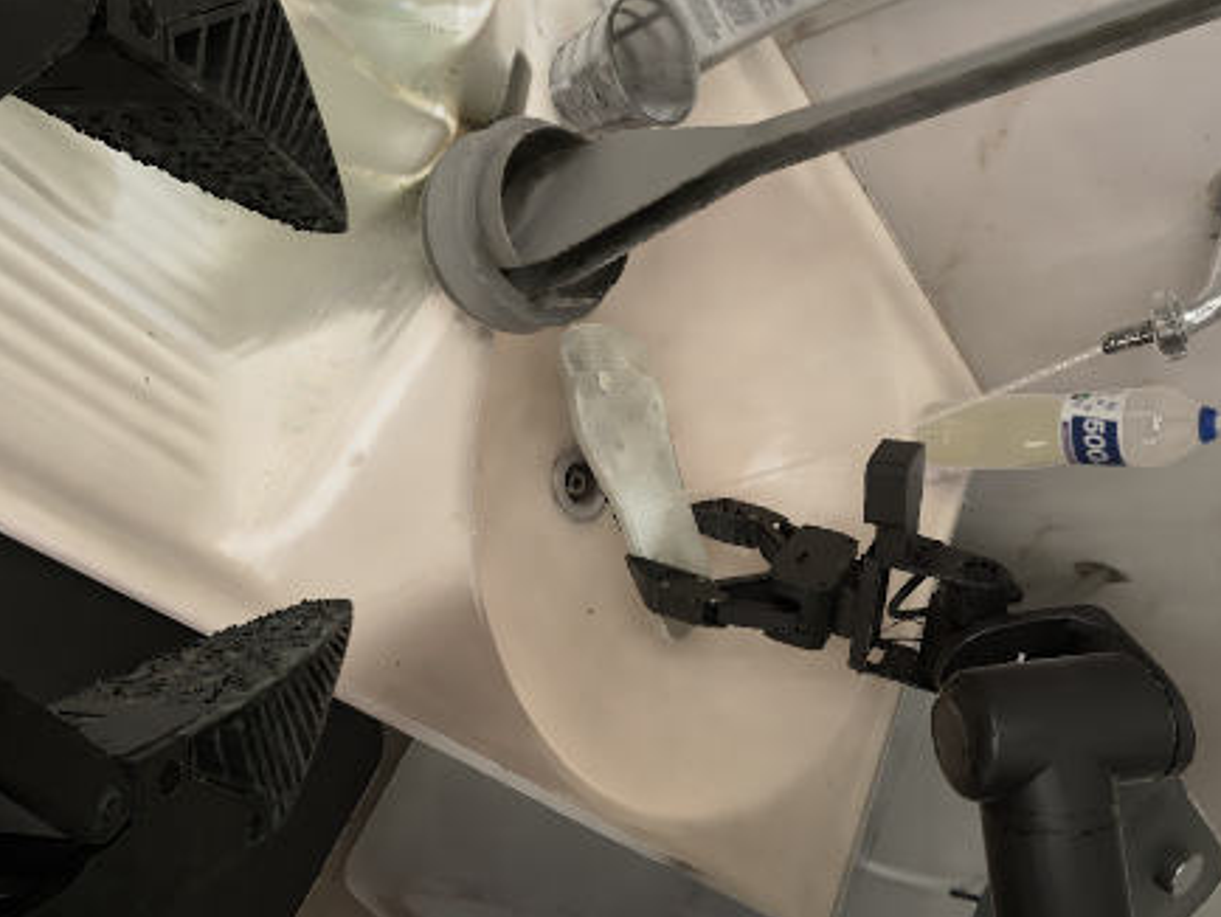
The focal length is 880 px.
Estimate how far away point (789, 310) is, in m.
0.739
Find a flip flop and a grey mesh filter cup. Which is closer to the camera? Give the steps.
Flip flop: pixel (600, 414), depth ~ 62.8 cm
Grey mesh filter cup: pixel (637, 74), depth ~ 48.6 cm
Compare the depths: 48.6 < 62.8
Closer: grey mesh filter cup
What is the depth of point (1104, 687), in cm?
49.8
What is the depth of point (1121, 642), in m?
0.532
